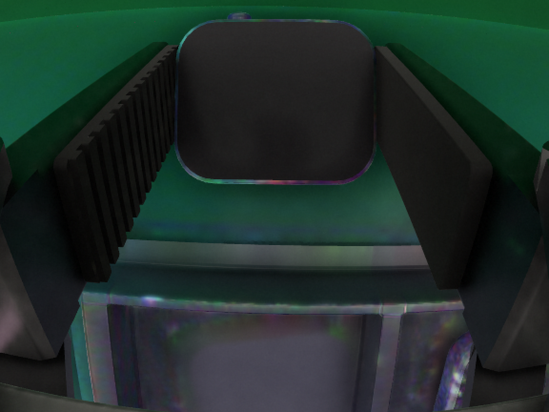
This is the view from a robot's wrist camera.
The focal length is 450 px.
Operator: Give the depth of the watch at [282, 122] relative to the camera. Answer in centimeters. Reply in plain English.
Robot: In this image, the depth of the watch at [282, 122] is roughly 10.1 centimeters.
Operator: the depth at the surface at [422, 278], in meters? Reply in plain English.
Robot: Relative to the camera, the surface at [422, 278] sits at a depth of 0.120 meters.
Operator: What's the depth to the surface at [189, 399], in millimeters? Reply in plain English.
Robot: The surface at [189, 399] lies at roughly 132 millimeters from the camera.
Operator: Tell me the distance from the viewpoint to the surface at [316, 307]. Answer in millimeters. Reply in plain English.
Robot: The surface at [316, 307] sits 109 millimeters from the camera.
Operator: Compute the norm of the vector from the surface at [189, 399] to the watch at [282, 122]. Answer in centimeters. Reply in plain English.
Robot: A straight line from the surface at [189, 399] to the watch at [282, 122] would be 9.1 centimeters long.
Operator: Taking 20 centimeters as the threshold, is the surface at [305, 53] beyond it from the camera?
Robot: nope
